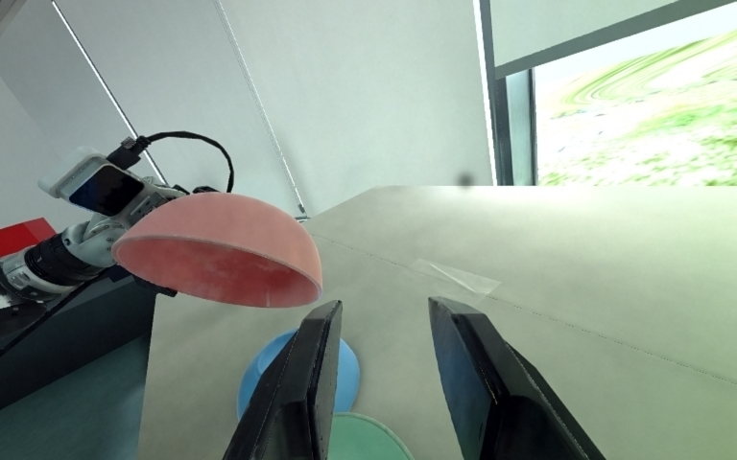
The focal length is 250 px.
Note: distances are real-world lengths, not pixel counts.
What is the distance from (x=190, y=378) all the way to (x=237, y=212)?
1.124 feet

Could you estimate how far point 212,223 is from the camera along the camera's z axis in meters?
0.133

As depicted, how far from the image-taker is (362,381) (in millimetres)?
269

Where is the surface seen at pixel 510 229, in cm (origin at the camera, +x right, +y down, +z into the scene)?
(26.0, -0.1, 45.8)

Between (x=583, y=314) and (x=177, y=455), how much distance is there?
44.6 centimetres

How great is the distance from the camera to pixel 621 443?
0.568 ft

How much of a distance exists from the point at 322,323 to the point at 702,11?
81.5cm

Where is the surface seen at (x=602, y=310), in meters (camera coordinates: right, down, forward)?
(0.248, 0.086, 0.265)

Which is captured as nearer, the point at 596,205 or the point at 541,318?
the point at 541,318

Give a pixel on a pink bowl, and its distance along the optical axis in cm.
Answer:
[179, 235], 12.5 cm

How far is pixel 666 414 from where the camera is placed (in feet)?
0.589

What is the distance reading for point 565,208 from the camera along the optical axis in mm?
470

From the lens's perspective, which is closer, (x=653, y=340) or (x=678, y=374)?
(x=678, y=374)

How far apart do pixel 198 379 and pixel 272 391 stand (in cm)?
39.1

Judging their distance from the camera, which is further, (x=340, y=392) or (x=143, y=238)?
(x=340, y=392)

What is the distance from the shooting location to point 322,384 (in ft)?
0.192

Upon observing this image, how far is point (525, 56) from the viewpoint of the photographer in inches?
25.51

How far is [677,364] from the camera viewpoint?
20.5 centimetres
